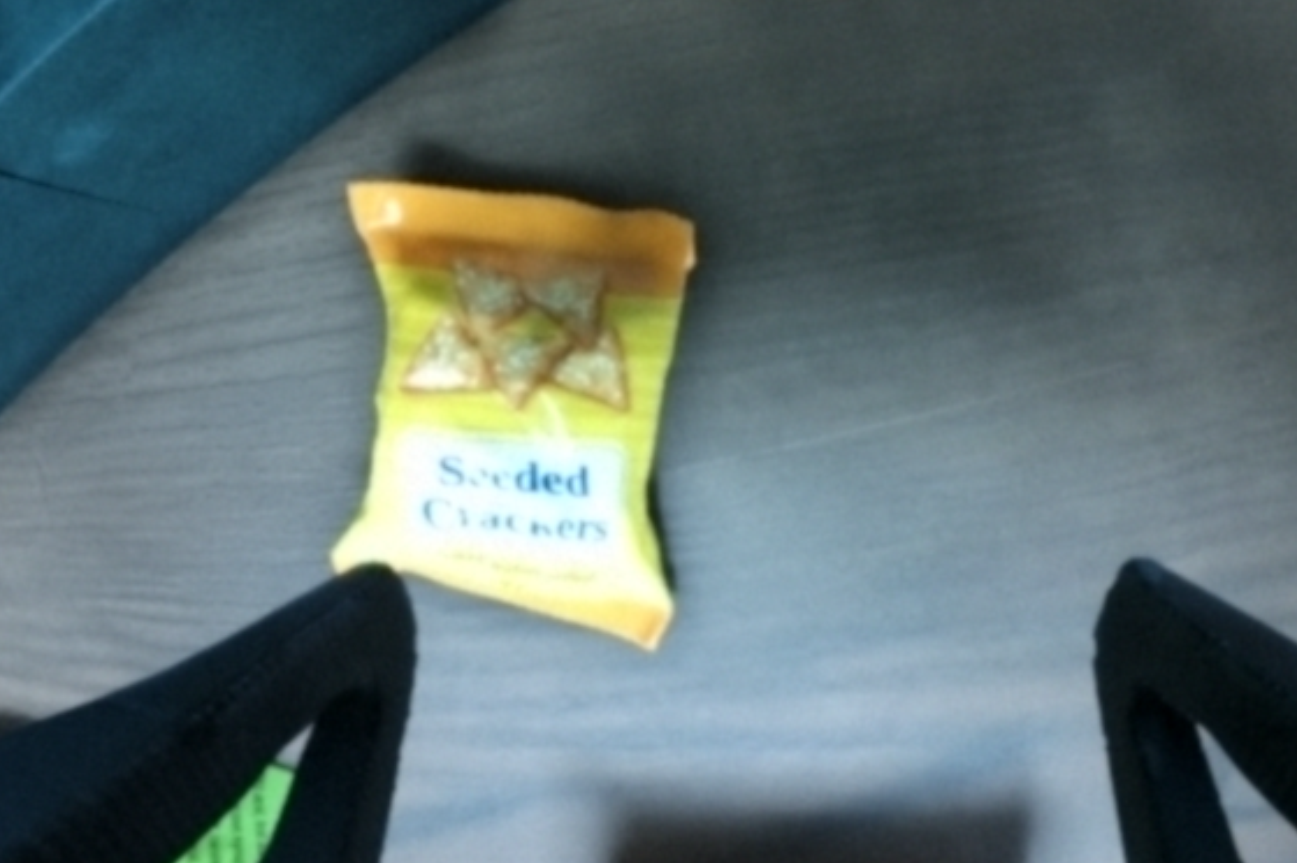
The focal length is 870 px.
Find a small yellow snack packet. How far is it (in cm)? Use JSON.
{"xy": [474, 381], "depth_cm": 14.3}
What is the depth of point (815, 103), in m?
0.168
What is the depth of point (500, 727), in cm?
17.2
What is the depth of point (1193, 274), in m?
0.163
